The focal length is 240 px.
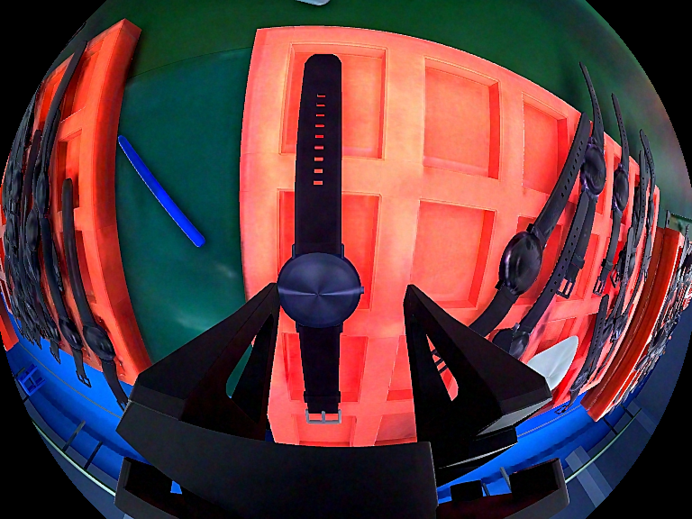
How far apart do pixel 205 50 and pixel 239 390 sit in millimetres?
213

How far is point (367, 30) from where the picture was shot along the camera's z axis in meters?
0.090

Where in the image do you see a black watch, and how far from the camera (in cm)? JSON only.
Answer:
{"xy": [310, 283], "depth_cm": 12.1}

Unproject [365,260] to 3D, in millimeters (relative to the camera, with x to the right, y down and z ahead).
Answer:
(11, 1, 141)

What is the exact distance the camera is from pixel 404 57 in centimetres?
9.6

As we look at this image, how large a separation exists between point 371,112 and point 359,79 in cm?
2.1

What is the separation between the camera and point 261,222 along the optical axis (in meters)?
0.119

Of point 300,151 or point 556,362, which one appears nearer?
point 300,151

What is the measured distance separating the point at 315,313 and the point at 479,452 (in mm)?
99

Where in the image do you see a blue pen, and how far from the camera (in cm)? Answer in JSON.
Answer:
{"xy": [124, 142], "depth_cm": 11.5}

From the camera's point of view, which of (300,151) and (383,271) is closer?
(300,151)

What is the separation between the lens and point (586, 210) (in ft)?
0.398

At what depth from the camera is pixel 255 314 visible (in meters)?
0.082

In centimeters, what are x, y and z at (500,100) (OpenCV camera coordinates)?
(9.4, -9.6, 10.4)

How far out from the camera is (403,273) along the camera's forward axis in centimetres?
13.2

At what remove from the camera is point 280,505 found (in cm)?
2.6

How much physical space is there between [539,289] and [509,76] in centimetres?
16.1

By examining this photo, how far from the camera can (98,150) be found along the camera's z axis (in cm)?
10.1

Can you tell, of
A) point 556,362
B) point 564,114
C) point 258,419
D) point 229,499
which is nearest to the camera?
point 229,499
